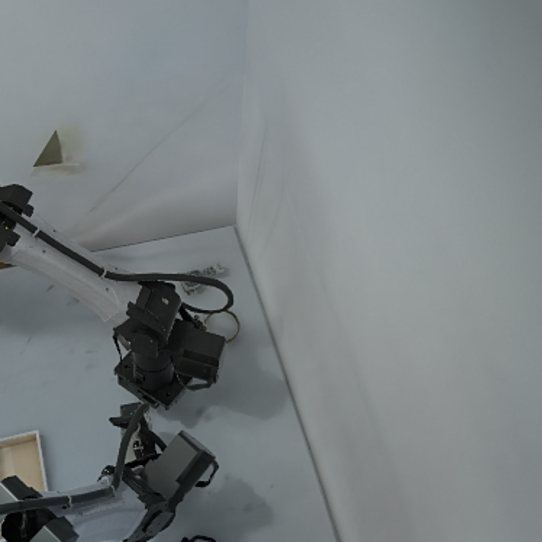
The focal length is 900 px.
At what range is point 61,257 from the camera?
1.083 metres

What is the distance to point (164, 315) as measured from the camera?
3.738 ft

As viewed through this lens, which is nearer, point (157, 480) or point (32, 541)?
point (32, 541)

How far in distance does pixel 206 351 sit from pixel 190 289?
31.8 cm

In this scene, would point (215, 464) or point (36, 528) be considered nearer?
point (36, 528)

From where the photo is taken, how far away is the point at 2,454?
129.9 centimetres

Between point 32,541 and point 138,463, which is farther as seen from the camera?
point 138,463

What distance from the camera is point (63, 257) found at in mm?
1084

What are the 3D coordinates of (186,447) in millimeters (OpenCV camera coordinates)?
(-105, 217, 1097)

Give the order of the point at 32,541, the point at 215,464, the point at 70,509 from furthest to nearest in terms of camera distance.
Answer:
the point at 215,464 > the point at 70,509 > the point at 32,541

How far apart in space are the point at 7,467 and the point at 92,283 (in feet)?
1.218

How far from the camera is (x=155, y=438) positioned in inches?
46.65

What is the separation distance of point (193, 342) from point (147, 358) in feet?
0.231

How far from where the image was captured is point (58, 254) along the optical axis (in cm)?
108.2

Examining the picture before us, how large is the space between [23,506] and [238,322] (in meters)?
0.689

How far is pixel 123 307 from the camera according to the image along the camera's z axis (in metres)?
1.110

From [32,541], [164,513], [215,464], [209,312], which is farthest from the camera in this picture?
[209,312]

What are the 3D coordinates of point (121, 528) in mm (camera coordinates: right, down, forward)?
(-167, 286, 985)

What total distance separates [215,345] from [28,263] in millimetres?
268

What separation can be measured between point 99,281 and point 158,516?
0.293 m

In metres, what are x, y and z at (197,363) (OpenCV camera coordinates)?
(-0.098, 0.123, 1.190)

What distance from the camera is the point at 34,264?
3.551 feet

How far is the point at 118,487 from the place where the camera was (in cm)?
98.9
